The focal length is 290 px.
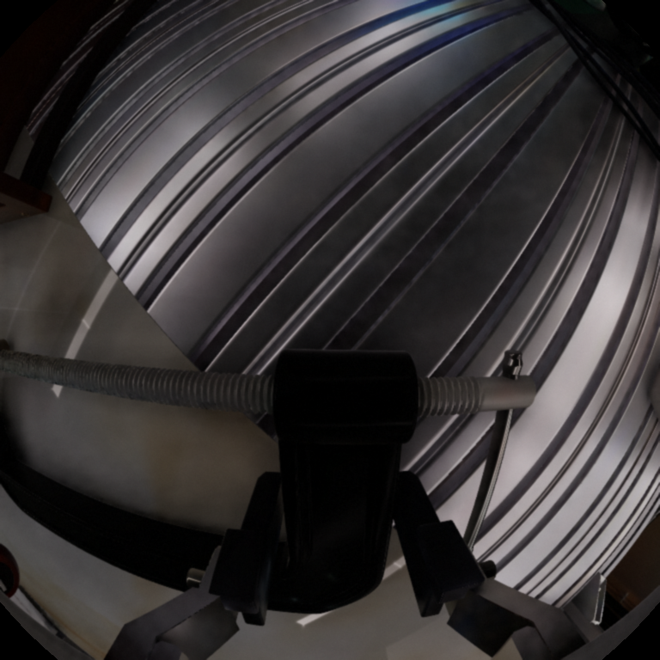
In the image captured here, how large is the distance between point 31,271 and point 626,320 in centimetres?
37.3

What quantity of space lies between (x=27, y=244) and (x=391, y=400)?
0.765 ft

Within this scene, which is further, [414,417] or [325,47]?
[325,47]

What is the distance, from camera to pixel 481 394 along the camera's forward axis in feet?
0.262

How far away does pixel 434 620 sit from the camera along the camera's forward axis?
0.112m

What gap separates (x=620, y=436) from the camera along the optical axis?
0.113 meters

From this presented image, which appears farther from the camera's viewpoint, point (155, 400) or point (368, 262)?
point (368, 262)

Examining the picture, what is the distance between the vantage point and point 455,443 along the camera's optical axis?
114mm

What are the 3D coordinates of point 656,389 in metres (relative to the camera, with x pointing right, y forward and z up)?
(0.213, 0.103, -0.039)

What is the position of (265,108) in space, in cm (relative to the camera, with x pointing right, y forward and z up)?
(-3.2, 11.6, 11.0)

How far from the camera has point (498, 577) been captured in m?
0.113

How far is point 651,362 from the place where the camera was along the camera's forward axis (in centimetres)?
11.3

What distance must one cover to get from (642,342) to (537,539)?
5.56 inches

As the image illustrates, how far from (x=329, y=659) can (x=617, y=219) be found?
36.1cm

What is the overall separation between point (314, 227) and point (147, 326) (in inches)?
3.42

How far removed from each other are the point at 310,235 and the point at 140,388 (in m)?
0.092

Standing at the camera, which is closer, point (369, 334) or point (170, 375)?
point (170, 375)

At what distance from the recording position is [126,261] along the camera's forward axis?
0.380 ft

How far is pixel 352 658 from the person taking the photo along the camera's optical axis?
112mm

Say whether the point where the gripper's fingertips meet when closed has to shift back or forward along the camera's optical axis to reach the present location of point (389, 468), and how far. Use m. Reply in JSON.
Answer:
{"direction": "back", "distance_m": 0.020}

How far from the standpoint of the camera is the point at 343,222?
115mm

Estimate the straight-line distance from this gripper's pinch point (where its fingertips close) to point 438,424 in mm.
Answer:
49

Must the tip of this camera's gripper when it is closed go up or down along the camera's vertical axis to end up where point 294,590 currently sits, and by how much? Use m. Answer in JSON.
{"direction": "down", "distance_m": 0.058}

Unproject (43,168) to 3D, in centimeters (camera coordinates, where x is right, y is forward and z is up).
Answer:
(-18.9, 10.6, 10.6)

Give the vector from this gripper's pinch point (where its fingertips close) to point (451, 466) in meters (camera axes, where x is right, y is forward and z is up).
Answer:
(0.050, 0.011, 0.001)
